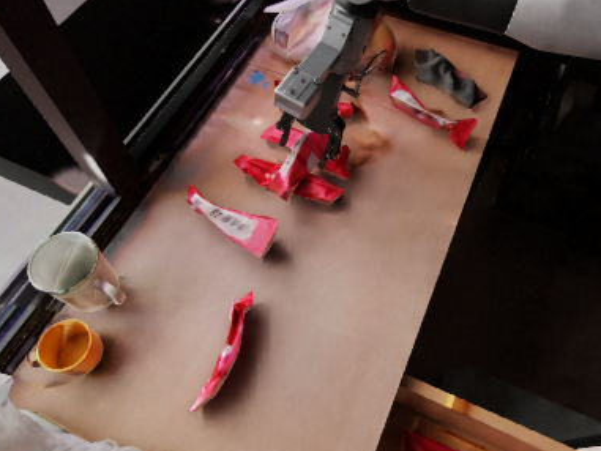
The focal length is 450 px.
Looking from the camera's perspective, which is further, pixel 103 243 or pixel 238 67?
pixel 238 67

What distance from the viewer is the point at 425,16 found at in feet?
3.000

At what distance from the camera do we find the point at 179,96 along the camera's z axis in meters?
0.802

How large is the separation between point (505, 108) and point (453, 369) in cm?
71.9

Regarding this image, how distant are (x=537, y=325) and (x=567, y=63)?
100.9 centimetres

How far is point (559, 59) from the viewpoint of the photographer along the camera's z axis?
0.860 metres

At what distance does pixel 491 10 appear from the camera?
0.496 m

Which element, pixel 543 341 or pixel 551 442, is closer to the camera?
pixel 551 442

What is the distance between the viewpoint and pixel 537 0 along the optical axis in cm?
46.8

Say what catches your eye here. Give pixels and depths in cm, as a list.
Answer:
- orange cup [82, 344]: 62.0 cm
- mug [52, 267]: 61.3 cm

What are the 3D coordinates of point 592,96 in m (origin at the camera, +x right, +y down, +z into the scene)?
(0.831, -0.364, 1.286)

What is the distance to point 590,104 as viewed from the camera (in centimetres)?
127.1

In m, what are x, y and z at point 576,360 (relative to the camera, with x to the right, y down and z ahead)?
(0.934, 0.457, 1.486)

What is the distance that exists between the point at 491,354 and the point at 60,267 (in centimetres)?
137.3

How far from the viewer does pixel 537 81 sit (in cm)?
163.3

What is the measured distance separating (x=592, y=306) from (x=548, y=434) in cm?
64.1

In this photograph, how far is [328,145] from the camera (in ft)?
2.236

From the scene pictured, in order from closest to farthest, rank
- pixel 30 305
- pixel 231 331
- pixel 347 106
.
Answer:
pixel 231 331, pixel 30 305, pixel 347 106
